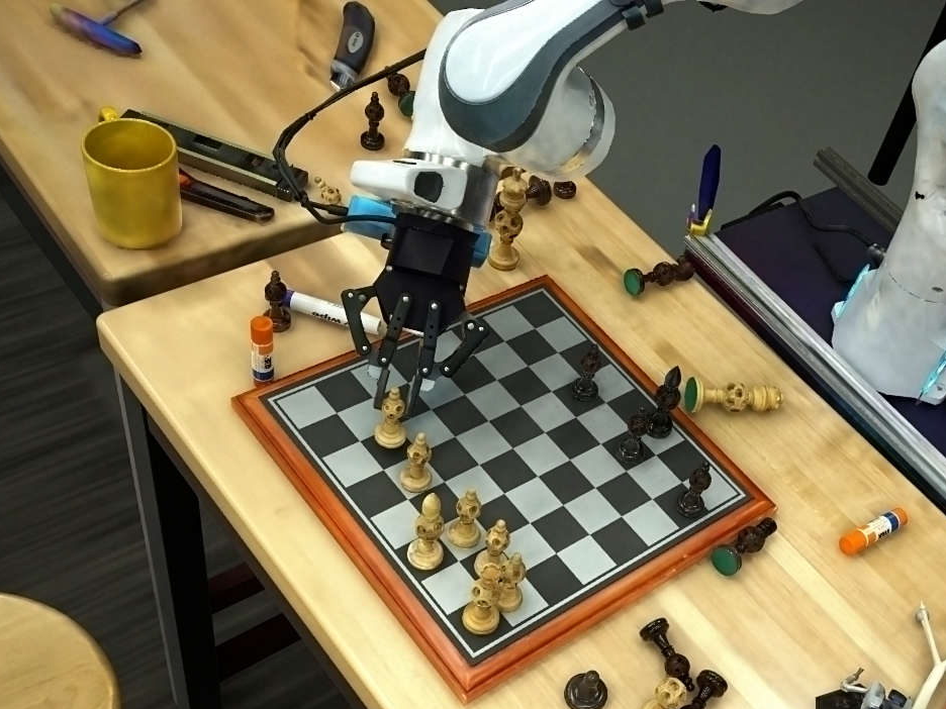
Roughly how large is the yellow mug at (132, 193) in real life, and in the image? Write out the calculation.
True span ≈ 12.7 cm
Opposite edges: (127, 118), (136, 248)
Span in pixels = √((136 - 127)² + (248 - 118)²) = 130 px
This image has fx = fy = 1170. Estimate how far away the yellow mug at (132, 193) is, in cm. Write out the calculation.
Distance = focal length · true span / span in pixels = 1170 · 12.7 / 130 = 114.3 cm
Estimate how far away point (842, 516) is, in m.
1.187
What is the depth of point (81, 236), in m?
1.195
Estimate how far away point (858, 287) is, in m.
1.439
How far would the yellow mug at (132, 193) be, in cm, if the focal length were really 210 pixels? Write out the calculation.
Distance = focal length · true span / span in pixels = 210 · 12.7 / 130 = 20.5 cm
